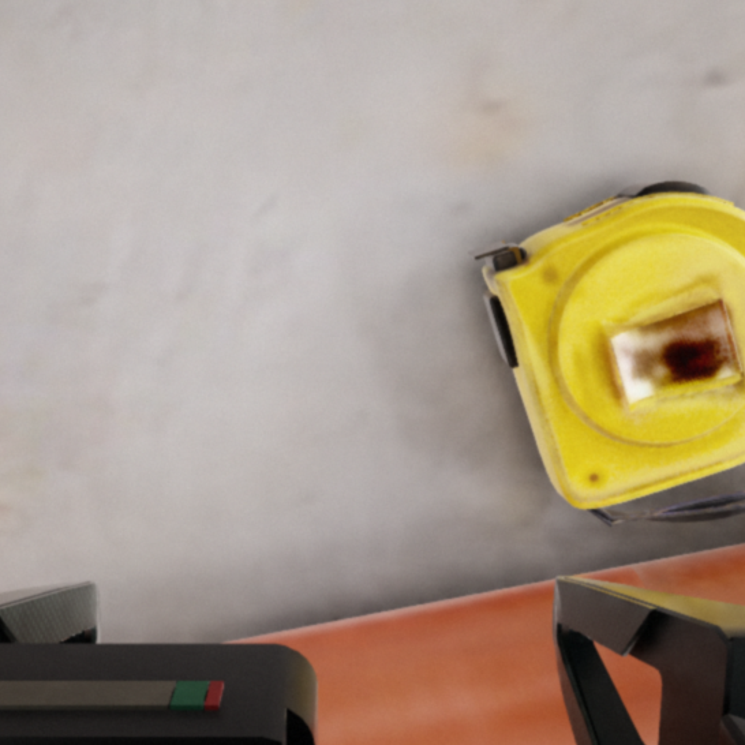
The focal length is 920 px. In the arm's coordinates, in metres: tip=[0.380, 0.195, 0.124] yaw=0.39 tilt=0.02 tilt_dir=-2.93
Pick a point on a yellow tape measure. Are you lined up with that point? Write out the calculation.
Yellow tape measure: pixel (678, 299)
Where the gripper would land: (339, 471)
Offset right in the picture ~ 0.088 m
Offset up in the picture ~ 0.060 m
Picture right, in the arm's axes = (cos(yaw), sin(yaw)) = (cos(0.39), sin(0.39)) = (0.925, 0.380)
Picture up, in the arm's axes = (-sin(yaw), cos(yaw)) = (-0.380, 0.925)
Move = offset right * picture right + offset up * picture up = 0.088 * (0.925, 0.380) + 0.060 * (-0.380, 0.925) = (0.059, 0.089) m
New position = tip + move = (0.380, 0.195) + (0.059, 0.089) = (0.439, 0.284) m
Length of the move = sqrt(0.059**2 + 0.089**2) = 0.107 m
Lined up (within 0.02 m)? 0.107 >= 0.02, so no
